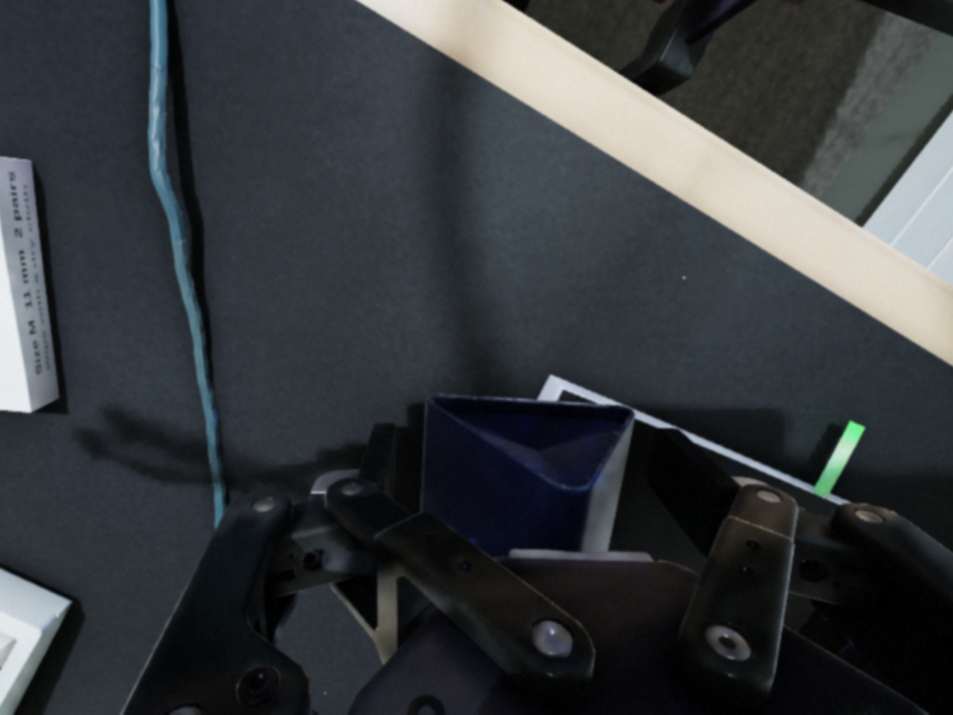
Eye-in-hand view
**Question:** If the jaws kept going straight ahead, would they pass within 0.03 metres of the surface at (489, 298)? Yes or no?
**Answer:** No

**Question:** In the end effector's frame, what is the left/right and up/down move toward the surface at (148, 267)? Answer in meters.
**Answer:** Left 0.132 metres and up 0.058 metres

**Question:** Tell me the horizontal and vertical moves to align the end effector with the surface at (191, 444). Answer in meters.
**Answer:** Left 0.128 metres and down 0.012 metres

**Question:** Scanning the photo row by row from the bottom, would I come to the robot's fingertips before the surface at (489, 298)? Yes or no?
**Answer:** Yes

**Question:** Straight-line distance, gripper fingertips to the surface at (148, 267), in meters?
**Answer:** 0.145 metres

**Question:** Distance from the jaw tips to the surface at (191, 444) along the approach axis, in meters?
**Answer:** 0.013 metres

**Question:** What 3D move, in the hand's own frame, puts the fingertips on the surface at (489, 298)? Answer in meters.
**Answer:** Left 0.010 metres, up 0.047 metres and forward 0.013 metres

